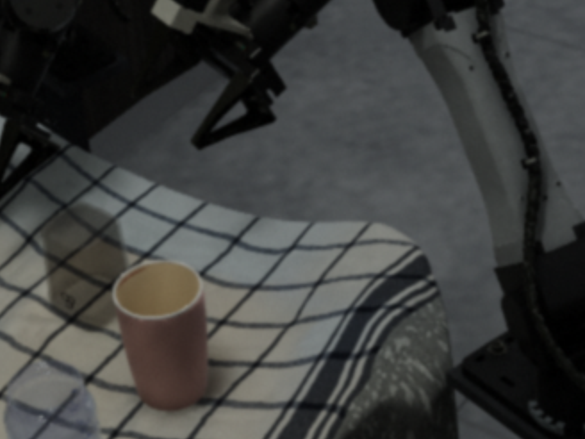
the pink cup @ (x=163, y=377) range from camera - 1.4 m
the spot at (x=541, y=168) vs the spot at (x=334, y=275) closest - The spot at (x=541, y=168)
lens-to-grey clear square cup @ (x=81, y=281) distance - 1.5 m
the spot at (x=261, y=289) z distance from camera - 1.6 m
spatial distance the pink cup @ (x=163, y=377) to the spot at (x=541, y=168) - 0.4 m
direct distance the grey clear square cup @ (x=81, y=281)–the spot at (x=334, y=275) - 0.2 m
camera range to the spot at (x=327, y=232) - 1.6 m
